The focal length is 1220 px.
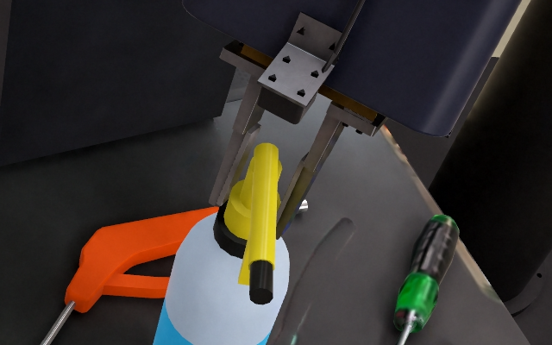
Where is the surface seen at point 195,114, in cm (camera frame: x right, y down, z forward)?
(-6.9, -5.0, 103.8)

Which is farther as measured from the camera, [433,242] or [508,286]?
[508,286]

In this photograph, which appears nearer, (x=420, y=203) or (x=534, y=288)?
(x=420, y=203)

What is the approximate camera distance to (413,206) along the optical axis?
106.4 cm

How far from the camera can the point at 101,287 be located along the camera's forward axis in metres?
0.91

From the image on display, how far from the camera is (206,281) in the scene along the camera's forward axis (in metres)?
0.71

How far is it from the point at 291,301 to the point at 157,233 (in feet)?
0.39

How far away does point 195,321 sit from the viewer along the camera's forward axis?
728mm

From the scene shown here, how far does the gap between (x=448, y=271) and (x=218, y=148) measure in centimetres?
22.1

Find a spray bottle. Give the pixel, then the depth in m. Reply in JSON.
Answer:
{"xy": [204, 293], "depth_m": 0.709}

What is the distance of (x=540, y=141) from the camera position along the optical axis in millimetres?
1220

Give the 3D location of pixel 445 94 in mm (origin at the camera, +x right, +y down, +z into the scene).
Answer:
(84, -39, 605)

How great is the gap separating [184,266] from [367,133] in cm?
15.5

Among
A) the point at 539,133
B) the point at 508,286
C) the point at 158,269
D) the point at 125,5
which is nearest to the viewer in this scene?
the point at 125,5

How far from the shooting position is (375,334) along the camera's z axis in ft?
3.18

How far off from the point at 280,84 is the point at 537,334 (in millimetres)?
926

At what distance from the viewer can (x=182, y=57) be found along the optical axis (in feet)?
3.17

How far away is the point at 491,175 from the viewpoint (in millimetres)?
1285

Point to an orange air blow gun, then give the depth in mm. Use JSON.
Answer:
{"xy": [96, 268], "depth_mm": 920}
